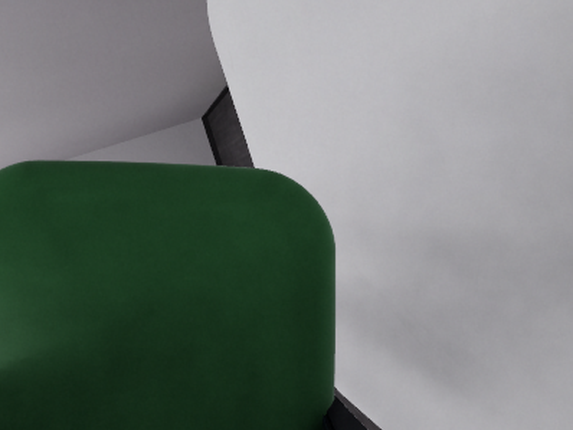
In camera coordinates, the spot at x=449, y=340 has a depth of 27.7 centimeters.
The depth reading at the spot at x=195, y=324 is 8.2 centimeters.
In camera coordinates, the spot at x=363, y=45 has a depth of 25.4 centimeters.
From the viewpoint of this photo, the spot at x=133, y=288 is 8.0 centimeters away.
